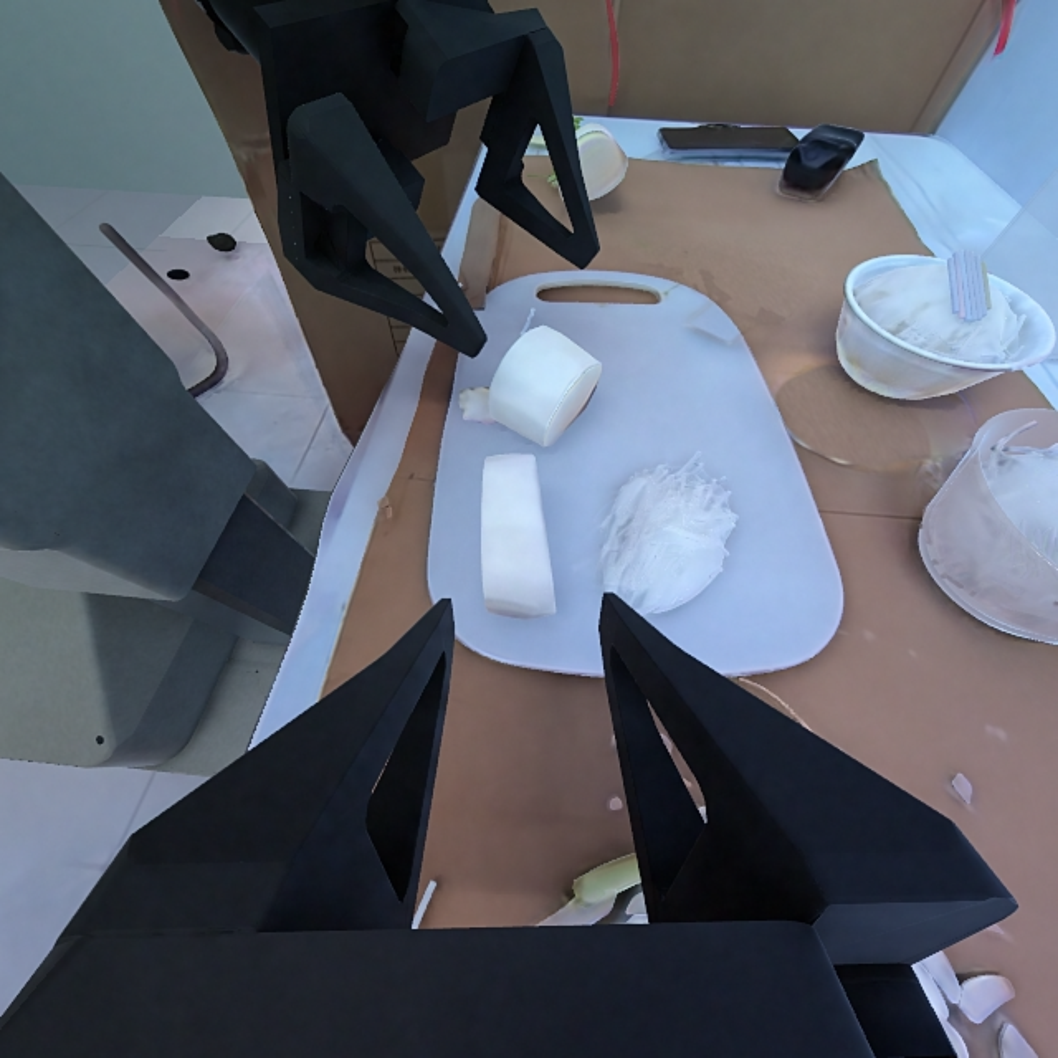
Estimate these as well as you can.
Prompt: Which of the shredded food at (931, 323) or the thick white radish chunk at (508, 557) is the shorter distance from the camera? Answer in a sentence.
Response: Of the shredded food at (931, 323) and the thick white radish chunk at (508, 557), the one in front from the camera's view is the thick white radish chunk.

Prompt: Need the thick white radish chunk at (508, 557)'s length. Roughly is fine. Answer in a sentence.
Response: The longest visible dimension of the thick white radish chunk at (508, 557) is 7 cm.

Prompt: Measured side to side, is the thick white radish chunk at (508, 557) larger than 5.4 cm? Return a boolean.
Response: False

